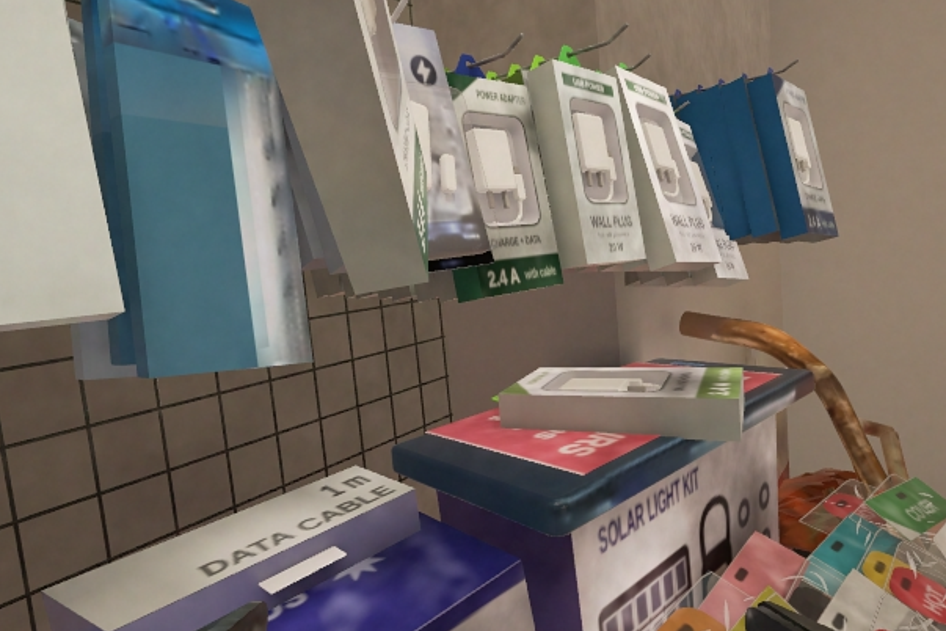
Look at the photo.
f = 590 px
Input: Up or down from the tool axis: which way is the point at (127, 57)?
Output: It's up.
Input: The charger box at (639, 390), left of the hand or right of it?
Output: right
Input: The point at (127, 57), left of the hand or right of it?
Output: left
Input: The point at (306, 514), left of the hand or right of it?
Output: left
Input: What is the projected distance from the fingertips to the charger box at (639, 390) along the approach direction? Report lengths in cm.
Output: 29 cm.
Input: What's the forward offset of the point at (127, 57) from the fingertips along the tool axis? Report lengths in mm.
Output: 170 mm in the pointing direction.
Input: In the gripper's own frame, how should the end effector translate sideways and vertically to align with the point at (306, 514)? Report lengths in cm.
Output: Go 11 cm to the left and 6 cm down.
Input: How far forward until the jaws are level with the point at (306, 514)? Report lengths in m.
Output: 0.23 m.
